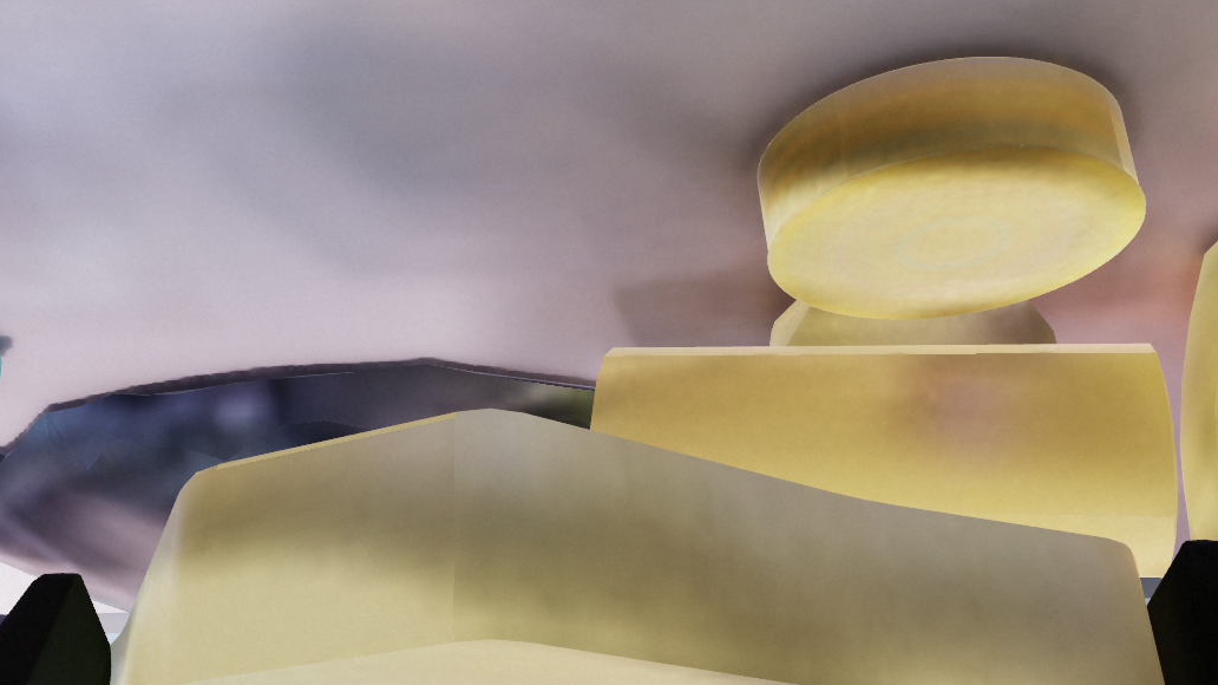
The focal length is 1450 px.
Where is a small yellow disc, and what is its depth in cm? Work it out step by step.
Pixel: (951, 221)
Endpoints: (763, 218), (1132, 157)
Size in pixels = sqrt((1132 - 763)^2 + (218 - 157)^2) = 374 px
Physical size: about 5.3 cm
Distance from the camera = focal length * physical size / size in pixels = 1450 * 5.3 / 374 = 20.5 cm
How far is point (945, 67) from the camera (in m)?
0.203
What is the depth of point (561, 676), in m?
0.090
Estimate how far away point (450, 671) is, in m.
0.088
